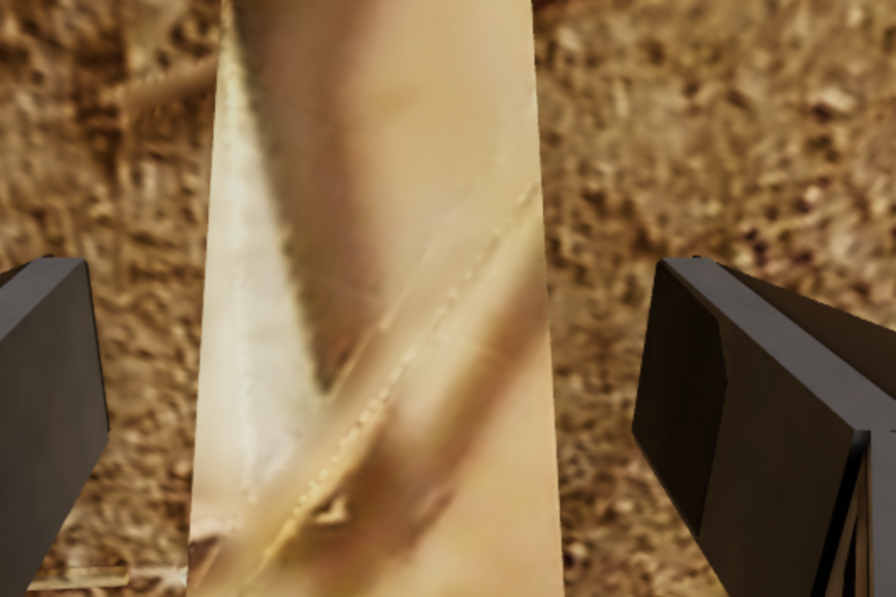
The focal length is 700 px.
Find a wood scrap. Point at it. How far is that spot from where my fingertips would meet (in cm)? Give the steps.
Where the fingertips would meet: at (371, 324), depth ≈ 10.0 cm
Wood scrap: at (385, 508), depth ≈ 11.4 cm
Ahead = object depth - fingertip depth = 11.4 - 10.0 = 1.4 cm
Right of the fingertips ≈ 0.3 cm
Down from the fingertips ≈ 3.2 cm
Straight-line distance = sqrt(ahead^2 + right^2 + down^2) = sqrt(1.4^2 + 0.3^2 + 3.2^2) = 3.5 cm
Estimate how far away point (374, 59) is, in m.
0.091
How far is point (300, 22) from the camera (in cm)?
9.0
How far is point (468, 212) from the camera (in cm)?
9.8
